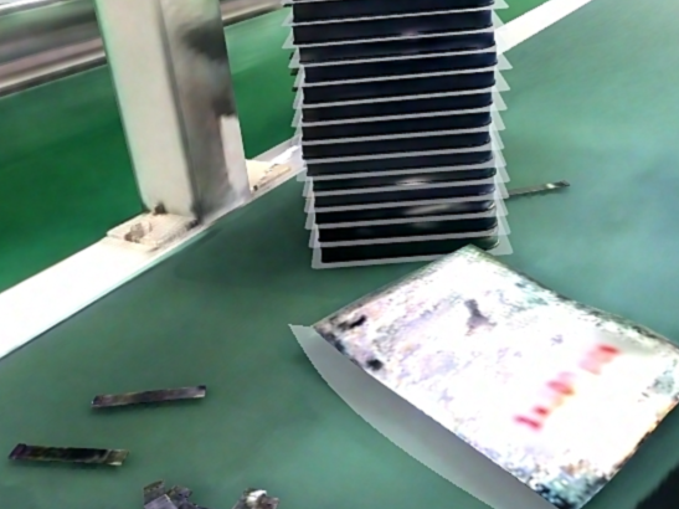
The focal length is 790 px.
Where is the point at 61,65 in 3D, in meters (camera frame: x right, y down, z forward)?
(-0.321, -0.219, 0.916)

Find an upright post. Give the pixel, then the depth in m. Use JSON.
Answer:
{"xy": [189, 168], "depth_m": 0.443}

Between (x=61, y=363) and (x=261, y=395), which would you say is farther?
(x=61, y=363)

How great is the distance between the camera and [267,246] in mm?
424

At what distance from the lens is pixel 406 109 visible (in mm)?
368

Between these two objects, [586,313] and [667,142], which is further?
[667,142]

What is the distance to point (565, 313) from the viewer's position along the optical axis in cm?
30.7

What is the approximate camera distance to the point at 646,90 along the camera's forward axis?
0.619 m

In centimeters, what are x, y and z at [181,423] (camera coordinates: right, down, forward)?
(-5.8, 6.3, 29.2)

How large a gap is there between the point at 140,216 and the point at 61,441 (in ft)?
0.663

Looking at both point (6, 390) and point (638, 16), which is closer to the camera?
point (6, 390)

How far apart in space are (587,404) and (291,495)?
102 millimetres

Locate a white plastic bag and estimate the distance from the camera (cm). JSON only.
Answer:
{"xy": [584, 406], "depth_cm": 25.9}

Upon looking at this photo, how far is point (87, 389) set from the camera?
0.318m

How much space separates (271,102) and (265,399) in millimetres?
452

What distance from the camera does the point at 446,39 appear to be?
355 millimetres

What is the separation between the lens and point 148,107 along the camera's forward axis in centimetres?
43.9

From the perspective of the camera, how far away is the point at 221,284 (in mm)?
389

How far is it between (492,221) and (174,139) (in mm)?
181

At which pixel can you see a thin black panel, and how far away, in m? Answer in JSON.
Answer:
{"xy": [406, 227], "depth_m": 0.392}
